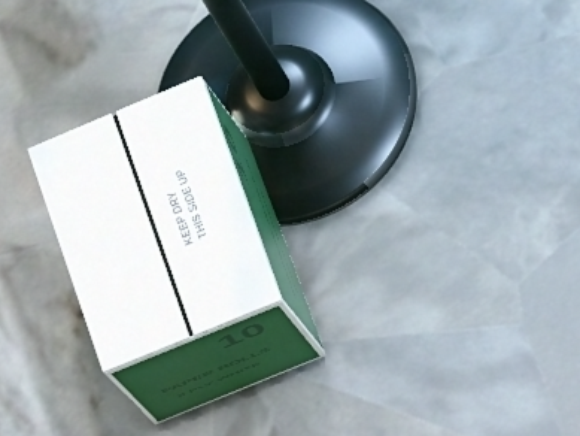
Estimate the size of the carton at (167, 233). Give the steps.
Physical size ≈ 31.7 cm
Edges: (121, 109), (227, 395)
Size in pixels = √((227 - 121)² + (395 - 109)²) = 305 px
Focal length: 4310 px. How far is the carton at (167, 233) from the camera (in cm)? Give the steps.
Depth = focal length · physical size / size in pixels = 4310 · 31.7 / 305 = 448.0 cm
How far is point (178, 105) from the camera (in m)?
4.36
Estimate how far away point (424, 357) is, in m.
4.41
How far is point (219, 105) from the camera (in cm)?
441.2
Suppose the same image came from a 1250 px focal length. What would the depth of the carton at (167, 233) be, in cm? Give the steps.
Depth = focal length · physical size / size in pixels = 1250 · 31.7 / 305 = 129.9 cm
